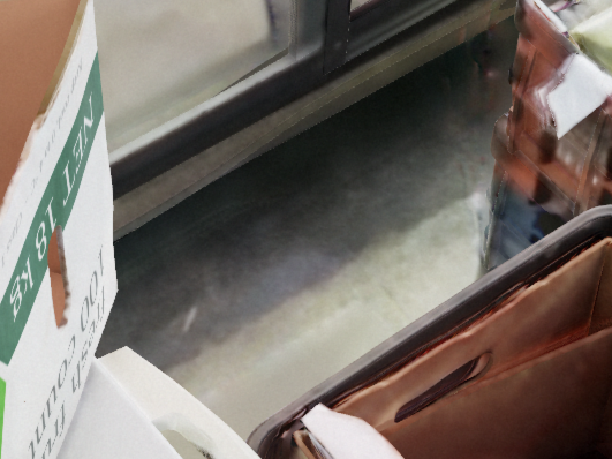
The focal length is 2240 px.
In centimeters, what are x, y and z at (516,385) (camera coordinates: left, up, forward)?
(-15.5, -11.5, 164.9)

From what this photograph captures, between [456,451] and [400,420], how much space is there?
4.8 cm

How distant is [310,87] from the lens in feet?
8.73

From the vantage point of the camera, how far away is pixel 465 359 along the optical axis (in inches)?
64.56

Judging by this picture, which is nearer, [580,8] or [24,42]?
[24,42]

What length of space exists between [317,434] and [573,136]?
996 millimetres

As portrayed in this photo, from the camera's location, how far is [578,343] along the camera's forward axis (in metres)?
1.66

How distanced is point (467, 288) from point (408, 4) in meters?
1.09

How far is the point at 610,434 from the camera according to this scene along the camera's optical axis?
5.829 feet

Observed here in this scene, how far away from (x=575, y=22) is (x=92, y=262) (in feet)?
3.63

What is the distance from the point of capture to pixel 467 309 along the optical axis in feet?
5.35

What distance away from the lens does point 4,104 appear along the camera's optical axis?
1381mm

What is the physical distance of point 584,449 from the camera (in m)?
1.80

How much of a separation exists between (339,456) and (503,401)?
0.628 feet

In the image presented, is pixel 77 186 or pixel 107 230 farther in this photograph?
pixel 107 230

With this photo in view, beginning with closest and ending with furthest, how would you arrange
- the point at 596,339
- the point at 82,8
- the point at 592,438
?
the point at 82,8, the point at 596,339, the point at 592,438

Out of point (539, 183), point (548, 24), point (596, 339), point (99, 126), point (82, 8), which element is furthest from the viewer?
point (539, 183)

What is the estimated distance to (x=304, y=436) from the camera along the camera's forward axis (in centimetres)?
153.6

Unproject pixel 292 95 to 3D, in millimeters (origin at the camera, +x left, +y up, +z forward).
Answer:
(16, 159, 2647)

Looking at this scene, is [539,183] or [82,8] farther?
[539,183]

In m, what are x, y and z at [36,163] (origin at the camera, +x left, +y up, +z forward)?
(0.146, 0.036, 1.212)

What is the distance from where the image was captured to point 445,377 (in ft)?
5.51

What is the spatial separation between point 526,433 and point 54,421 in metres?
0.46
